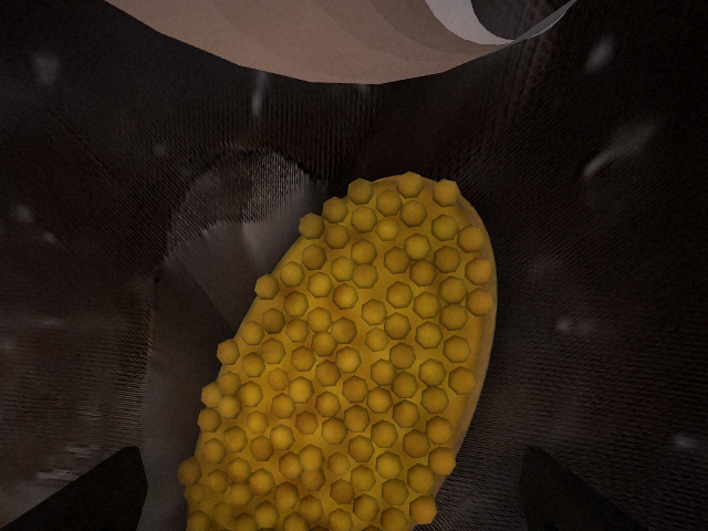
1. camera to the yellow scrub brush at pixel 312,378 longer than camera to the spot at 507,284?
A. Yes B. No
B
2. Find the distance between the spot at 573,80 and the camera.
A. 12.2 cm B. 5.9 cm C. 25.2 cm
A
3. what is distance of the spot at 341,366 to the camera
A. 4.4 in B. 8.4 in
A
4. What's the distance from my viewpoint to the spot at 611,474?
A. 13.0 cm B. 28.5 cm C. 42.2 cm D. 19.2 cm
A
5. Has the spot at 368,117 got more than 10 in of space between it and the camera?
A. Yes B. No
B
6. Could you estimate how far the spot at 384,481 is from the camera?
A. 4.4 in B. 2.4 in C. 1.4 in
A
